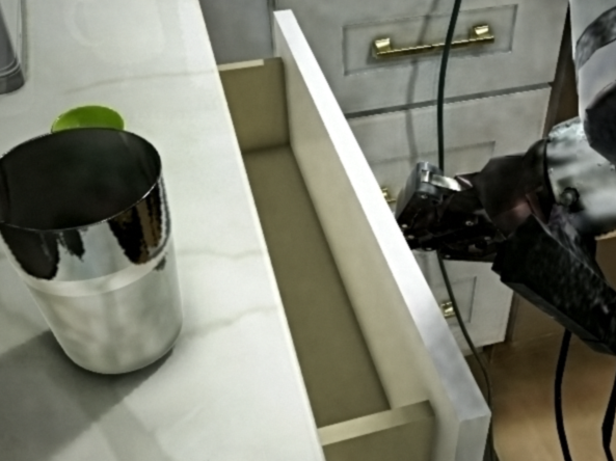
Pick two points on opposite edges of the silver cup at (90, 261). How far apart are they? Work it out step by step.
Actual size: about 10.9 cm
Opposite edges: (64, 129), (112, 373)
Size in the image = sqrt((112 - 64)^2 + (373 - 129)^2) = 249 px
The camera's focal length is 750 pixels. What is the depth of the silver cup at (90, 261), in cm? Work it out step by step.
Distance from the camera = focal length * actual size / size in the image = 750 * 10.9 / 249 = 32.8 cm
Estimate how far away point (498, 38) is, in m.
0.959
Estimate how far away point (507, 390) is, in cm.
147.0
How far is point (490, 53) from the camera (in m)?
0.968
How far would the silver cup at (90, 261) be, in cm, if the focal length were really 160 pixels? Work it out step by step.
Distance from the camera = focal length * actual size / size in the image = 160 * 10.9 / 249 = 7.0 cm
